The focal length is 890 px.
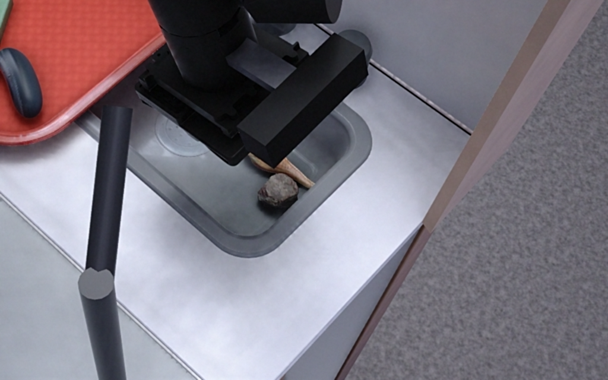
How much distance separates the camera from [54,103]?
2.471 ft

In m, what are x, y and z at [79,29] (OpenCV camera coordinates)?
(-0.199, -0.142, 0.793)

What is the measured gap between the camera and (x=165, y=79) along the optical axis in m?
0.614

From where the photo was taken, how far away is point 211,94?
1.969ft

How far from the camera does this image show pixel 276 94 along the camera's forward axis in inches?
21.61

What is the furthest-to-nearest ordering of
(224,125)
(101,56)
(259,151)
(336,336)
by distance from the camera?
(336,336), (101,56), (224,125), (259,151)

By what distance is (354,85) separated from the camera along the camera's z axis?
0.571 meters

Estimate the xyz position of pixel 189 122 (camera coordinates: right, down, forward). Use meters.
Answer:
(-0.080, -0.047, 0.621)

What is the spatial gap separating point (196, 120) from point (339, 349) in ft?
1.438

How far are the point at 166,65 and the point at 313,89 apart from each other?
0.129 meters

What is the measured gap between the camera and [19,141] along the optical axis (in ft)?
2.345

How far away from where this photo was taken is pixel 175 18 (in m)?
0.541

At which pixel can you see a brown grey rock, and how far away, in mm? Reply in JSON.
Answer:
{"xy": [284, 187], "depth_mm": 794}

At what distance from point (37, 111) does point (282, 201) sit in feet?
0.723

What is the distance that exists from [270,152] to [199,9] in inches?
3.76

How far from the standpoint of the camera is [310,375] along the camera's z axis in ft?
2.992

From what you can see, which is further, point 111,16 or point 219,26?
point 111,16

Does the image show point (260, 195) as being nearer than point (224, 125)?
No
